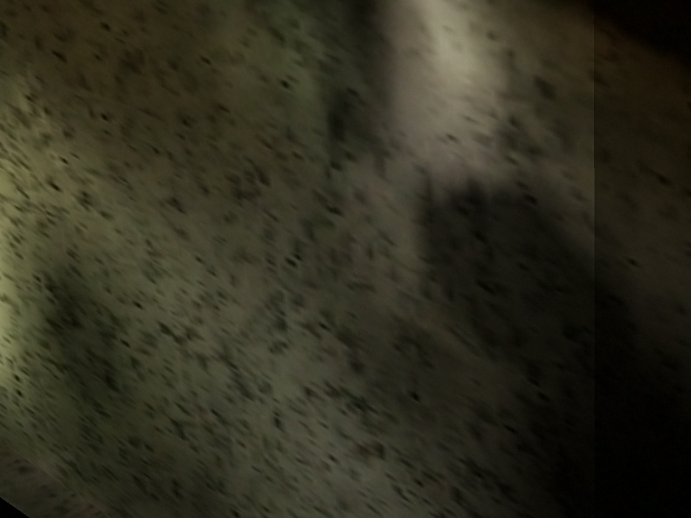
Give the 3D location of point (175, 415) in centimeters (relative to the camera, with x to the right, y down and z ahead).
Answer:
(-7.1, 6.5, 106.1)

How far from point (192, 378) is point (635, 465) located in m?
0.250

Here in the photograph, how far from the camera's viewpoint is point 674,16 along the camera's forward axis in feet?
2.451

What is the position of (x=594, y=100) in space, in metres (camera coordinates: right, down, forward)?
(0.077, -0.049, 0.788)

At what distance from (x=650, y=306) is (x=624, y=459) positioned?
66mm

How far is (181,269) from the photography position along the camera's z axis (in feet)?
3.315

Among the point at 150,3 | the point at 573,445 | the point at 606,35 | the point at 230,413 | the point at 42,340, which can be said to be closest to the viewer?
the point at 606,35

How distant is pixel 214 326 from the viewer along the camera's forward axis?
1010mm

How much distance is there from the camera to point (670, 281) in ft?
2.611

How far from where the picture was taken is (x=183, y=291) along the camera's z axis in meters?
1.016

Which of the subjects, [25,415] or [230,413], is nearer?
[230,413]

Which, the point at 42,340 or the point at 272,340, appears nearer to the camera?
the point at 272,340

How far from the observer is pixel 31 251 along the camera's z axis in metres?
1.097

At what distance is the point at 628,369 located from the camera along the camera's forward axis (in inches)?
32.62

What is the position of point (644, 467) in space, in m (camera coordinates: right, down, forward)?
(0.099, 0.069, 0.843)

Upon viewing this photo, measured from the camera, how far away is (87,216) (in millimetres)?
1049

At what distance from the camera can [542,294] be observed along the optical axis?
84.6cm

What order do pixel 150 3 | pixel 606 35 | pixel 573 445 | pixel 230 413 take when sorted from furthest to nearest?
pixel 230 413 > pixel 150 3 > pixel 573 445 > pixel 606 35

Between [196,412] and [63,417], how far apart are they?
0.111m

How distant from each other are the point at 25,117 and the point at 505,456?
10.86 inches

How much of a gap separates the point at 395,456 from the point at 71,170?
0.194 m

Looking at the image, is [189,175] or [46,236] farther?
[46,236]

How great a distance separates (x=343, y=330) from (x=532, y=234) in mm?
127
